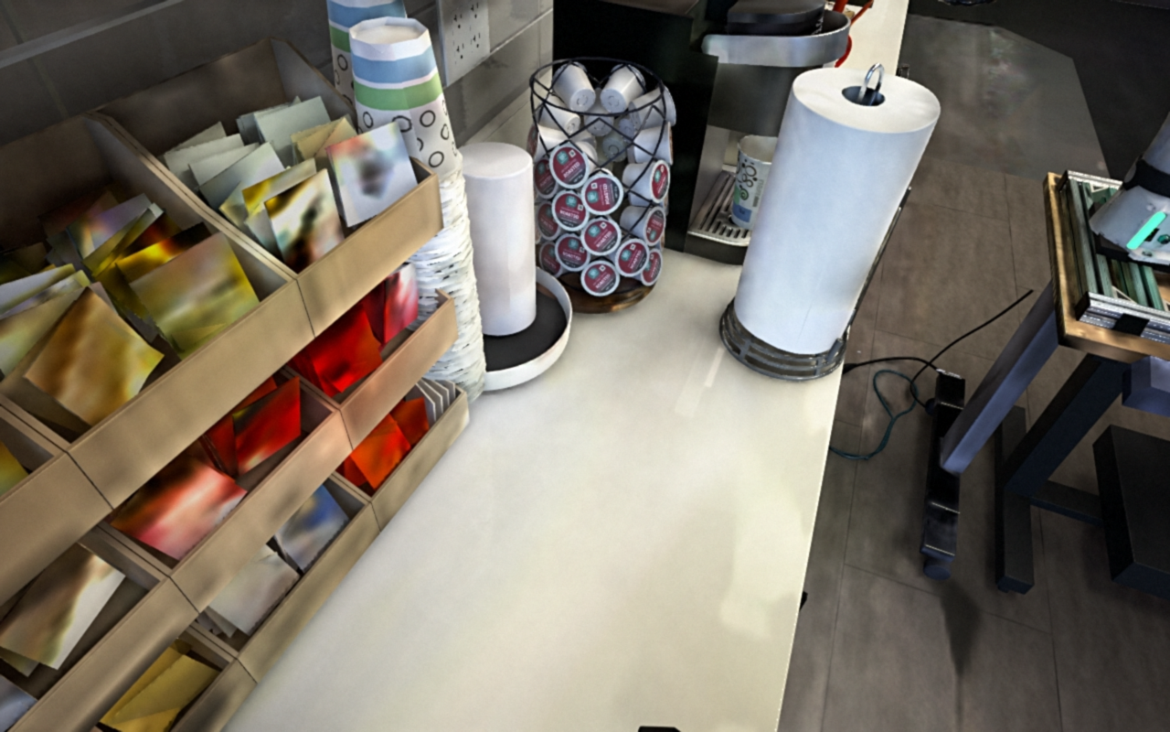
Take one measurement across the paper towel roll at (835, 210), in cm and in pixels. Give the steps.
True size ≈ 13.8 cm
Endpoints: (767, 181), (886, 232)
Size in pixels = √((886 - 767)² + (232 - 181)²) = 129 px
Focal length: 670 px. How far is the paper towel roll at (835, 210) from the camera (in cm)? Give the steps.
Distance from the camera = focal length × true size / size in pixels = 670 × 13.8 / 129 = 71.7 cm
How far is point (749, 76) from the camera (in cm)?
81.9
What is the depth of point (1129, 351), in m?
1.10
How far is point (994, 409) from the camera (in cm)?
155.4
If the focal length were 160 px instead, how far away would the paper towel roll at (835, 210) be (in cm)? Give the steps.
Distance from the camera = focal length × true size / size in pixels = 160 × 13.8 / 129 = 17.1 cm
